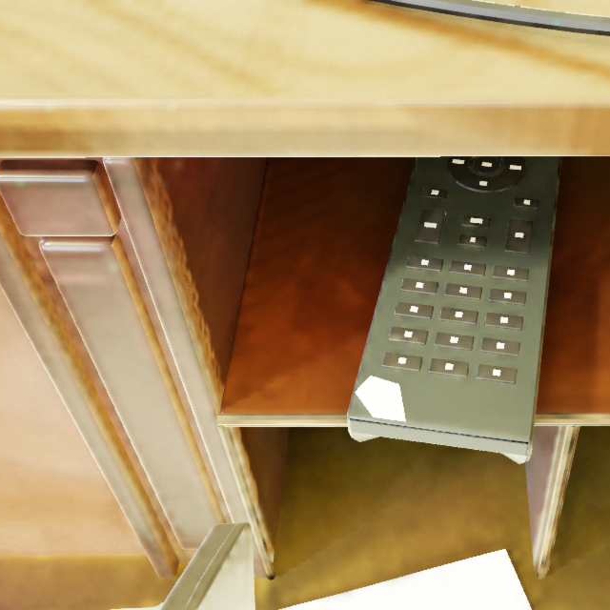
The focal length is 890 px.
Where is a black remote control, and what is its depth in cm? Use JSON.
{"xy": [443, 266], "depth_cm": 27.9}
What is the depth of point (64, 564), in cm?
36.6
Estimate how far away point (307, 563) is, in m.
0.366
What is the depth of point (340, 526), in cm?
37.7
